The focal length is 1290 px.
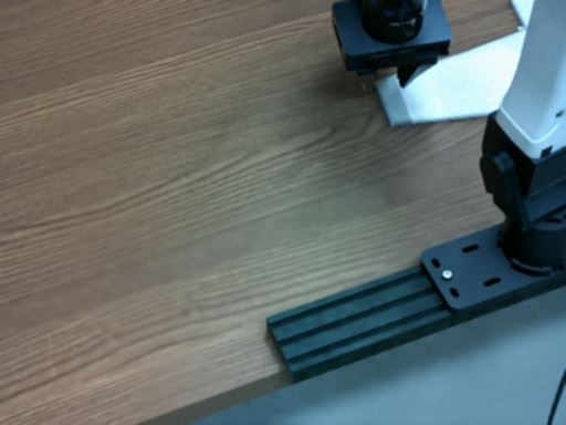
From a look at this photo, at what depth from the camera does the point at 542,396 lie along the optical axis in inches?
75.99

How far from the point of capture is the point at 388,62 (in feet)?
3.942

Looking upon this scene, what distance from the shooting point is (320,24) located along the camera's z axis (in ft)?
4.513

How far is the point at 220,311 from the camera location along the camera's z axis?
1.136 m

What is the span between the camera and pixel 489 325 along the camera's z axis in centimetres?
201.6

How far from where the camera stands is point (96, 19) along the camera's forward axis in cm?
139.3

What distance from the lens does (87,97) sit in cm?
131.5

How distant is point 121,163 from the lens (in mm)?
1255

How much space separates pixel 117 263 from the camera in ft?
3.852

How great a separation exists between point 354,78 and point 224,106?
0.136 m

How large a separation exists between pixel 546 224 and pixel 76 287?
41.6 centimetres

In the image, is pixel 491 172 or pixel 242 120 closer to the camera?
pixel 491 172

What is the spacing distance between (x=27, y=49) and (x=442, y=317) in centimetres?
55.0

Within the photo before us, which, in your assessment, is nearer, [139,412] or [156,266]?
[139,412]

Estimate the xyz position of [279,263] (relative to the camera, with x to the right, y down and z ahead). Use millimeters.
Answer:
(-3, 46, 1168)

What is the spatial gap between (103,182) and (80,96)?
12.2 centimetres

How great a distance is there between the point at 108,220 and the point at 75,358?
15.4 centimetres

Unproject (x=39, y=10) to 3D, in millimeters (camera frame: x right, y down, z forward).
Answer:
(-265, -219, 1405)

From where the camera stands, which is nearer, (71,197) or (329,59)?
(71,197)

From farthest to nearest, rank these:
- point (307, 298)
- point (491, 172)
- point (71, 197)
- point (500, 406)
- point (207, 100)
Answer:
point (500, 406) → point (207, 100) → point (71, 197) → point (307, 298) → point (491, 172)

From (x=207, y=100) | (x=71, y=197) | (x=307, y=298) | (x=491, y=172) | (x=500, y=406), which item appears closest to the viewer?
(x=491, y=172)

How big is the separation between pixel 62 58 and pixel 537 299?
98.4 cm

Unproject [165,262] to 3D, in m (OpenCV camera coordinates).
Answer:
(-0.107, 0.046, 1.173)
